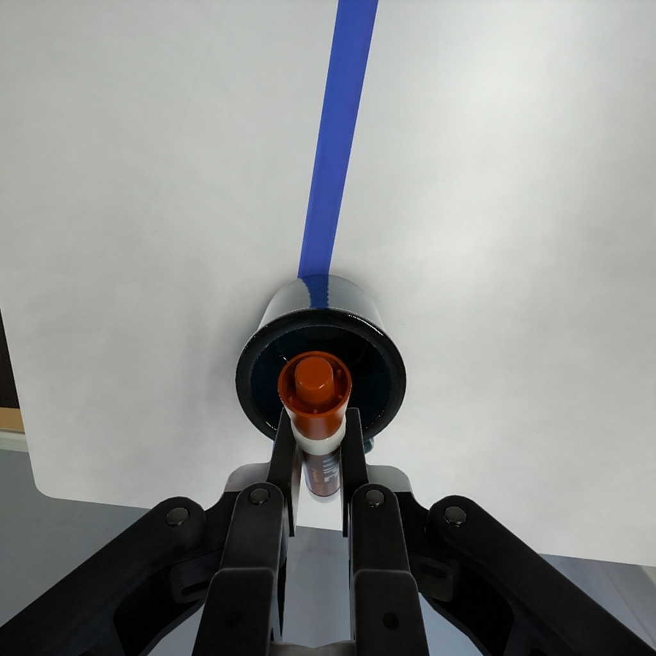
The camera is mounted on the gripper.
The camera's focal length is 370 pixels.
1. From the camera, how far is the spot at pixel 600,401? Tell me briefly.
Close to 13 in.
2. Distance of the spot at pixel 118,409 from camera < 6 in? Yes or no?
No
3. Give me the depth of the spot at pixel 514,250. Tell me briefly.
Depth: 11 in.
4. Which has the lower depth value, the spot at pixel 419,54 or the spot at pixel 4,266? Tell me briefly.
The spot at pixel 419,54, it seems.
5. I need the actual distance from the spot at pixel 419,54 to the spot at pixel 118,409, not the on-screen one. Answer in a sentence.
That's roughly 15 in.
6. The spot at pixel 385,245 is less than 20 in from camera, true? Yes or no?
Yes
